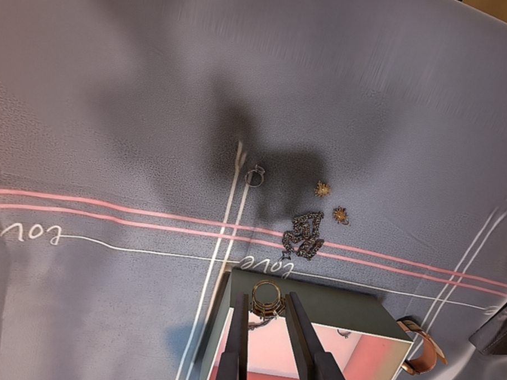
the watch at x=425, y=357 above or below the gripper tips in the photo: below
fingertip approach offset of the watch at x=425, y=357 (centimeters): 12.8
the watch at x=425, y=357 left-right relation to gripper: right
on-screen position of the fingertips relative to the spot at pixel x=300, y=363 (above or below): above
